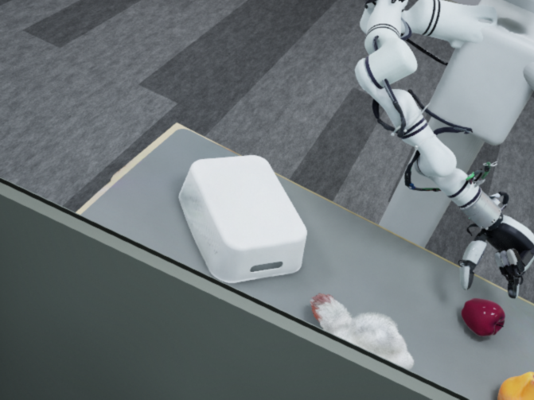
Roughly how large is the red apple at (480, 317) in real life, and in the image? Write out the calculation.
Actual span ≈ 7.5 cm
Endpoints: (469, 329), (495, 303)
Span in the image = √((495 - 469)² + (329 - 303)²) = 37 px
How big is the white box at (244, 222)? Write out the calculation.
Actual span ≈ 28.6 cm
Endpoints: (212, 158), (271, 276)
Span in the image = √((271 - 212)² + (276 - 158)²) = 132 px
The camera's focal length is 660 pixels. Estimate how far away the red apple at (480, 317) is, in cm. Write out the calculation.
Depth = focal length · actual span / span in the image = 660 · 7.5 / 37 = 133.8 cm
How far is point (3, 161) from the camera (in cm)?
245.8
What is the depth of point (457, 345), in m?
1.342
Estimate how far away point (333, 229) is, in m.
1.501
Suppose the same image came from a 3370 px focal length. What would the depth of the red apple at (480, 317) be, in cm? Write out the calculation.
Depth = focal length · actual span / span in the image = 3370 · 7.5 / 37 = 683.1 cm
